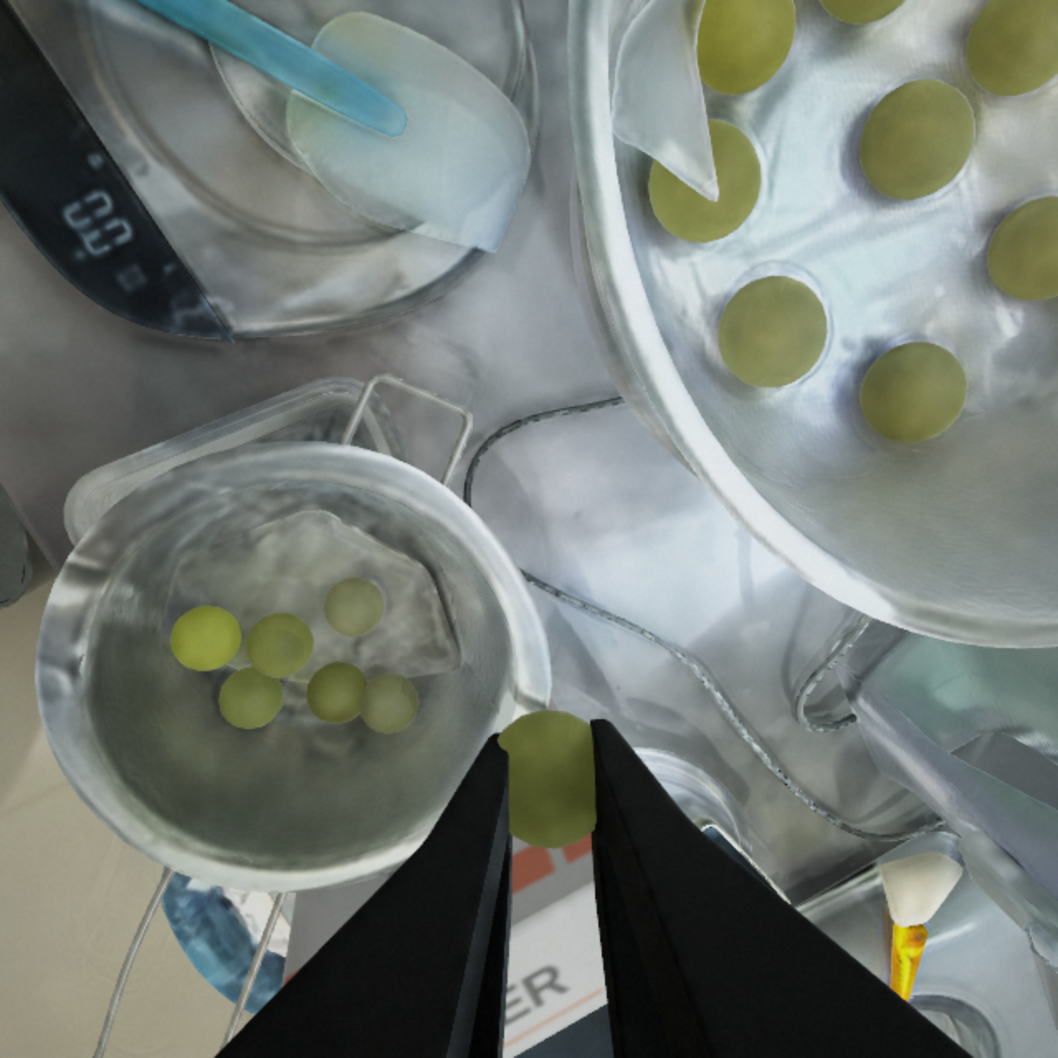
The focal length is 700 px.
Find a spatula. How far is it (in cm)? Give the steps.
Position in the image: (457, 157)
Opposite edges: (298, 151), (386, 20)
Apparent size = √((386 − 298)² + (151 − 20)²) = 158 px
Physical size ≈ 5.2 cm
Distance from the camera = focal length × physical size ÷ apparent size = 700 × 5.2 ÷ 158 = 23.0 cm
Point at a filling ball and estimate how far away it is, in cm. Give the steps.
Position in the image: (552, 754)
Opposite edges: (541, 711), (559, 847)
Apparent size = √((559 − 541)² + (847 − 711)²) = 137 px
Physical size ≈ 1.9 cm
Distance from the camera = focal length × physical size ÷ apparent size = 700 × 1.9 ÷ 137 = 9.7 cm
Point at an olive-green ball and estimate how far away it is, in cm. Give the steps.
Position in the image: (791, 334)
Opposite edges: (735, 294), (811, 370)
Apparent size = √((811 − 735)² + (370 − 294)²) = 107 px
Physical size ≈ 3.6 cm
Distance from the camera = focal length × physical size ÷ apparent size = 700 × 3.6 ÷ 107 = 23.6 cm
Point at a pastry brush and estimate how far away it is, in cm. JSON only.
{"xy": [924, 883], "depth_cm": 34.0}
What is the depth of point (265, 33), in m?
0.220
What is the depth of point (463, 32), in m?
0.246
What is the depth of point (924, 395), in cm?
23.4
